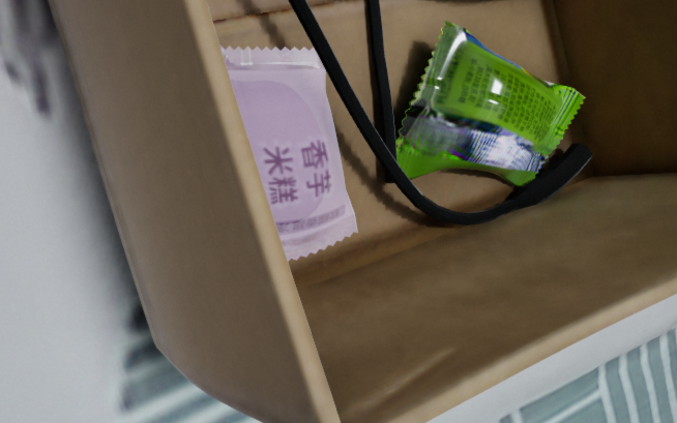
Operator: Find the depth of the black cord at pixel (543, 187). Answer in cm.
Robot: 19.2 centimetres
Operator: Could you estimate how far the point at (23, 390) is from the camera (cm)?
Robot: 14.3 centimetres
Operator: How distant is the point at (215, 286) from the point at (385, 351) (cm)?
Robot: 3.2 centimetres
